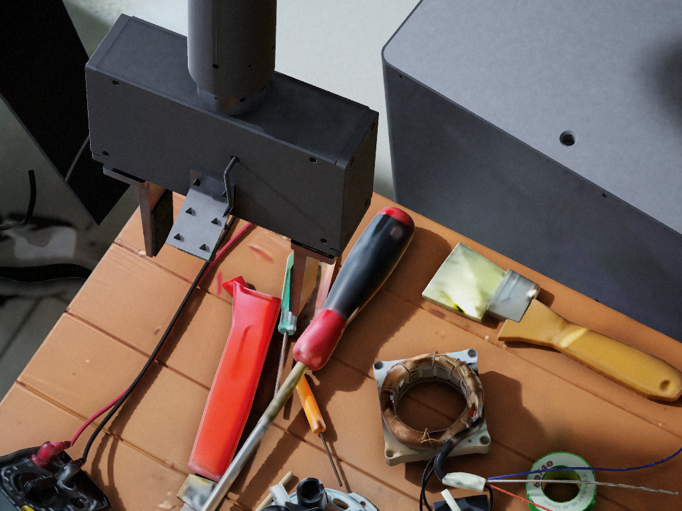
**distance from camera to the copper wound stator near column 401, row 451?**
approx. 1.56 metres

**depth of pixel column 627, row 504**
approx. 1.56 metres

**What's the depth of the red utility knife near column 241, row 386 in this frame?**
approx. 1.59 metres

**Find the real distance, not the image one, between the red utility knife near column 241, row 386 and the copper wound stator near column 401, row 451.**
approx. 0.11 metres

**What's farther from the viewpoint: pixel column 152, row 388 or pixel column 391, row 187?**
pixel column 391, row 187

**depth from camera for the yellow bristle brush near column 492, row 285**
approx. 1.62 metres

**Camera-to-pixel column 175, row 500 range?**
approx. 1.57 metres

